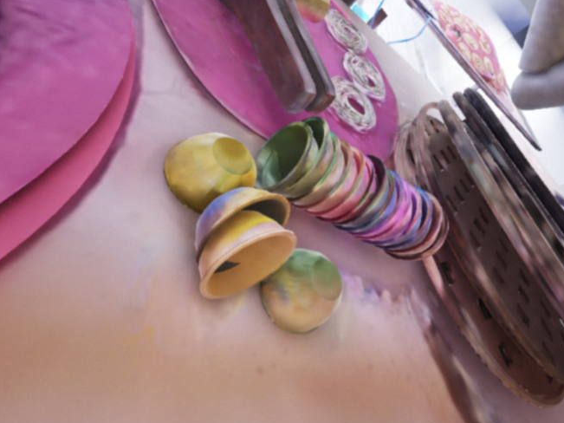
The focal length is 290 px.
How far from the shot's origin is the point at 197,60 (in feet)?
0.762

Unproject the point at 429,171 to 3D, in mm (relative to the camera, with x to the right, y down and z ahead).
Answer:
(145, -39, 304)

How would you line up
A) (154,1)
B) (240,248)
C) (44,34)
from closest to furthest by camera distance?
(240,248), (44,34), (154,1)

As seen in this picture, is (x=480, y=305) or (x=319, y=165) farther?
(x=480, y=305)

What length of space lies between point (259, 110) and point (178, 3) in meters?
0.112

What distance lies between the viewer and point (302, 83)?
0.225 m

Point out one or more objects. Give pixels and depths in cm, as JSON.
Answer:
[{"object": "small green container", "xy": [310, 292], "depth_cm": 17.4}]

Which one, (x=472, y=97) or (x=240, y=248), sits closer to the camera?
(x=240, y=248)

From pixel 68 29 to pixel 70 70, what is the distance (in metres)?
0.032

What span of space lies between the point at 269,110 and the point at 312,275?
0.506 feet

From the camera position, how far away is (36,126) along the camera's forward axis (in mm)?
136

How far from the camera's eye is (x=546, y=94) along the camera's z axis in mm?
601

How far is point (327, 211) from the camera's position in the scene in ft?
0.703

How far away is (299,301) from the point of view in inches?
6.83

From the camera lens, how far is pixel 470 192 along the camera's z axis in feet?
1.338

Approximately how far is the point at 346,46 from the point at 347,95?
103mm

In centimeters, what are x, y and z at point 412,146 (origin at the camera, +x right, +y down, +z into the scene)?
(14.4, -7.2, 34.0)

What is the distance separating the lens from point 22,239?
0.121 metres
